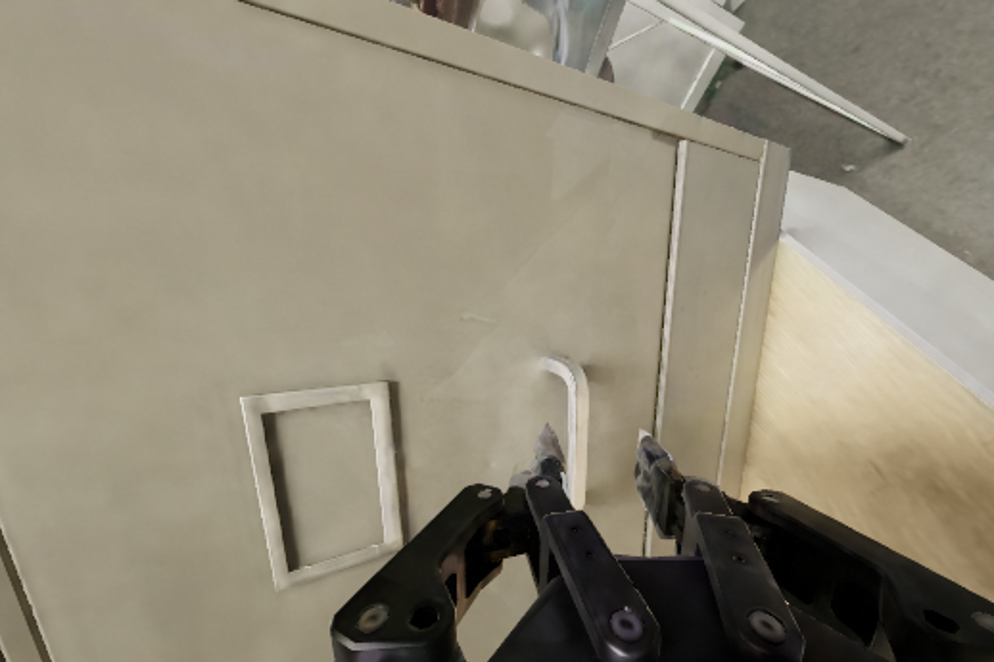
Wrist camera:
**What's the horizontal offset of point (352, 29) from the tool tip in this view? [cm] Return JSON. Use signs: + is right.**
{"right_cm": -9.5}

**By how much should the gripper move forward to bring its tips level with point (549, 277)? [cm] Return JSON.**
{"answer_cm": 5.4}

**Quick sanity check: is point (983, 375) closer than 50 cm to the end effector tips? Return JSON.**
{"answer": true}

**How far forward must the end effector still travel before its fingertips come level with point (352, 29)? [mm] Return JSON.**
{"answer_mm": 7}

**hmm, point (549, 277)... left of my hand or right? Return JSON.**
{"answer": "left"}

